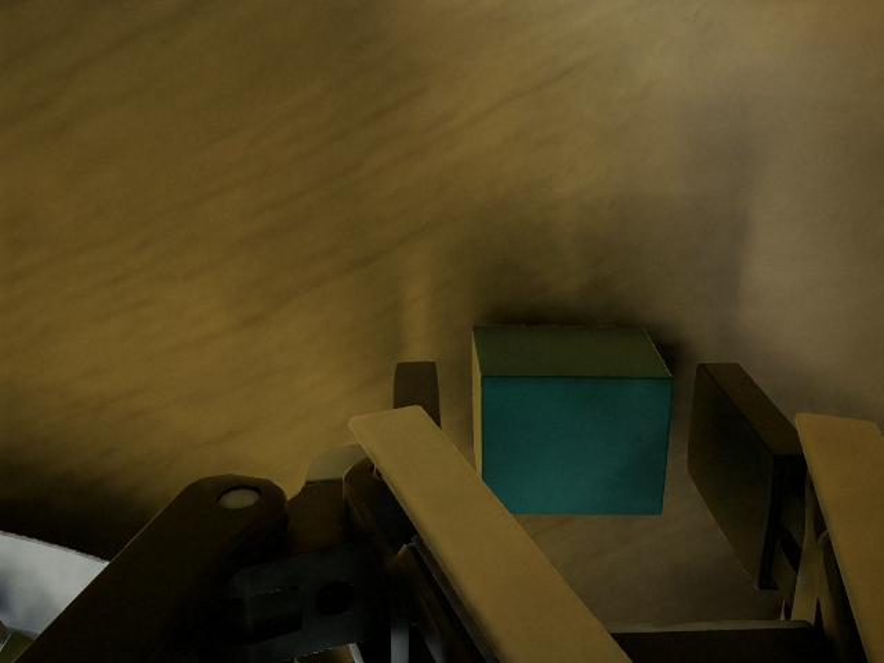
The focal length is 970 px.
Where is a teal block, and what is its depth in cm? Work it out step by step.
Position in the image: (544, 390)
Opposite edges: (474, 419), (669, 421)
Size in pixels = √((669 − 474)² + (421 − 419)²) = 195 px
Real size ≈ 3.3 cm
Depth = focal length × real size / size in pixels = 970 × 3.3 / 195 = 16.4 cm
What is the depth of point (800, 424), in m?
0.120
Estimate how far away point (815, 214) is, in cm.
17.6
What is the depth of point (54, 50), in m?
0.163
